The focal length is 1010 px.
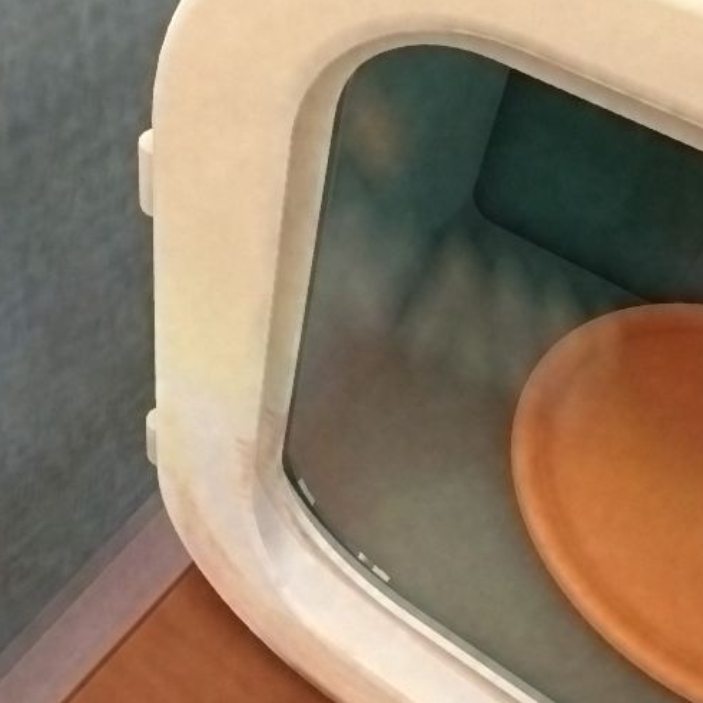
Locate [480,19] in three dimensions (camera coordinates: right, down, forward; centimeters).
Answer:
(0.9, -2.5, 7.5)

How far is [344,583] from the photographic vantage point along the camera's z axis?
0.162m

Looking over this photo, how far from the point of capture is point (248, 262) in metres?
0.111

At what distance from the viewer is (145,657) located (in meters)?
0.184

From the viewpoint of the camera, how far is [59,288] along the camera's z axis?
7.81 inches

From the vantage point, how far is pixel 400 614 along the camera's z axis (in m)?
0.159

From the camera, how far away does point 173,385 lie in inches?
5.44

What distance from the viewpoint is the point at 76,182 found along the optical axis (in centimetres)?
18.9

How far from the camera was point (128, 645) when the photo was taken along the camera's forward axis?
0.185m

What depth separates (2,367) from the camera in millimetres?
193

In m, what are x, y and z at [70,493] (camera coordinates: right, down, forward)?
(-0.066, 0.033, 0.233)
